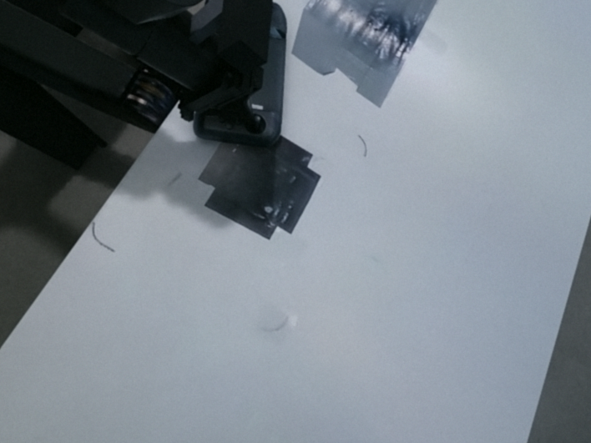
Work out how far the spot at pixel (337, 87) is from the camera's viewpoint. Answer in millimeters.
448 mm.
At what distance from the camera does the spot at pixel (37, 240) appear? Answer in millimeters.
981 mm or so.
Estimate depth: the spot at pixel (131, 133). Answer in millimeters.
Looks like 1087 mm.
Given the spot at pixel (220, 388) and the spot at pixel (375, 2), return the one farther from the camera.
That's the spot at pixel (375, 2).
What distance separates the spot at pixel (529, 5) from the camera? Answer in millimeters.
Looks like 570 mm.
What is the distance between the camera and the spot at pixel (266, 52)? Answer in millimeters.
The spot at pixel (266, 52) sits about 200 mm away.
